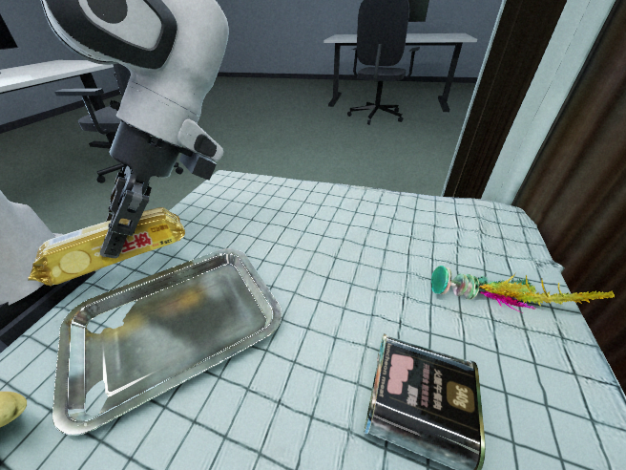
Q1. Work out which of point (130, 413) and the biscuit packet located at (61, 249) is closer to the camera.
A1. point (130, 413)

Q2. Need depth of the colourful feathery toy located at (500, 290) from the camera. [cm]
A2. 39.3 centimeters

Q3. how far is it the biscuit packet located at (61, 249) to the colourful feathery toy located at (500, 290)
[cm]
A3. 56.4 centimeters

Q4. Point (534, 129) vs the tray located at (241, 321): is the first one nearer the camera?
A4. nope

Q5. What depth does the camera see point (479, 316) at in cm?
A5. 38.7 centimeters

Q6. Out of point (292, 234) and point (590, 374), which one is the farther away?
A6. point (292, 234)

